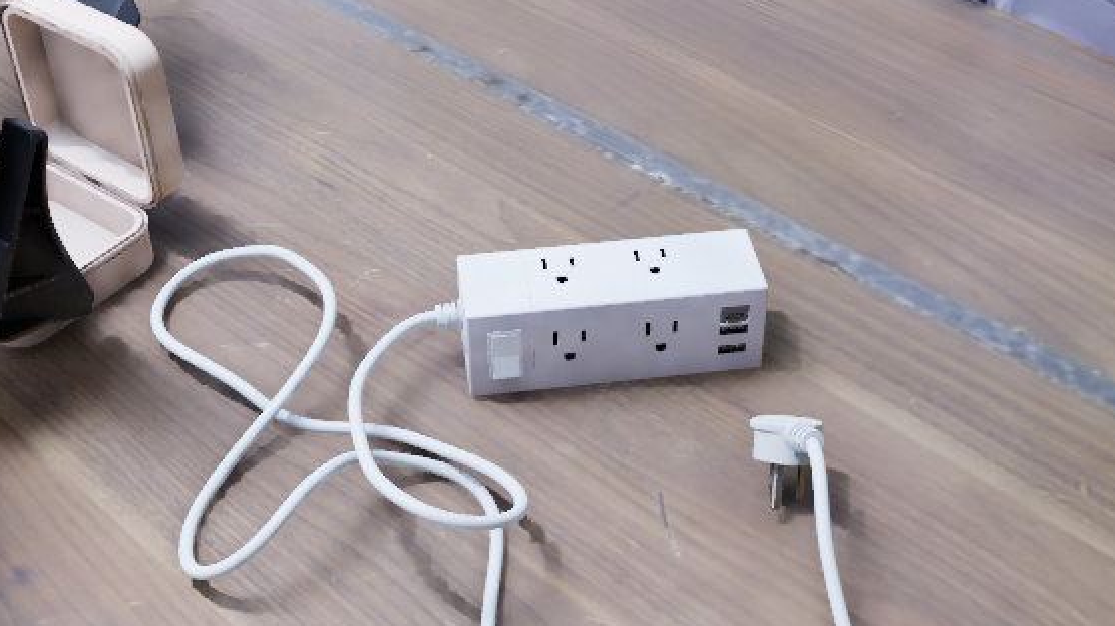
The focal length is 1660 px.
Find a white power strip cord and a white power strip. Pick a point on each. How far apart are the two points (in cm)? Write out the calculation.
White power strip cord: at (189, 356), depth ≈ 78.6 cm
White power strip: at (588, 299), depth ≈ 75.7 cm
Offset across the image ≈ 19.0 cm
Depth offset = 78.6 - 75.7 = 2.9 cm
Distance = √(offset across the image² + depth offset²) = √(19.0² + 2.9²) = 19.2 cm
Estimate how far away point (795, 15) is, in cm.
104.6
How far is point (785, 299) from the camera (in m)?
0.833
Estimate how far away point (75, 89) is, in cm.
87.1
